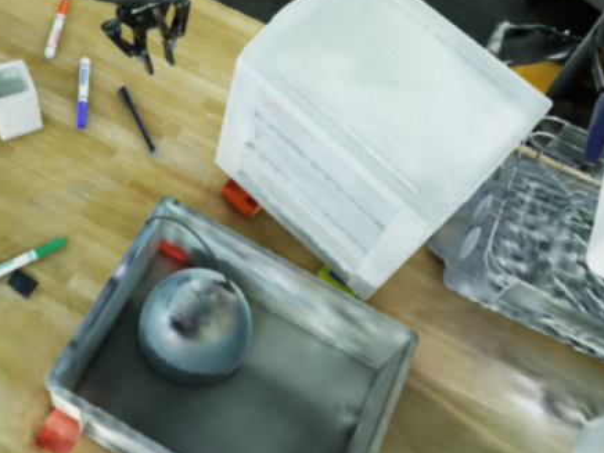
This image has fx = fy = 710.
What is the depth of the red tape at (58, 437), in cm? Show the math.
Real span ≈ 5.1 cm
Edges: (49, 452), (71, 417)
Span in the image = √((71 - 49)² + (452 - 417)²) = 41 px
Depth = focal length · real span / span in the image = 710 · 5.1 / 41 = 88.3 cm
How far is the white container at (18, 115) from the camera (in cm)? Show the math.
Real span ≈ 11.5 cm
Edges: (1, 63), (22, 134)
Span in the image = √((22 - 1)² + (134 - 63)²) = 74 px
Depth = focal length · real span / span in the image = 710 · 11.5 / 74 = 110.3 cm
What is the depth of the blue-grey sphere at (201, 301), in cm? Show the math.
Real span ≈ 13.7 cm
Edges: (147, 298), (247, 305)
Span in the image = √((247 - 147)² + (305 - 298)²) = 100 px
Depth = focal length · real span / span in the image = 710 · 13.7 / 100 = 97.3 cm
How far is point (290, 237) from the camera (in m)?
1.112
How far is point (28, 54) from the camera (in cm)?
121.9
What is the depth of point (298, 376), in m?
1.003
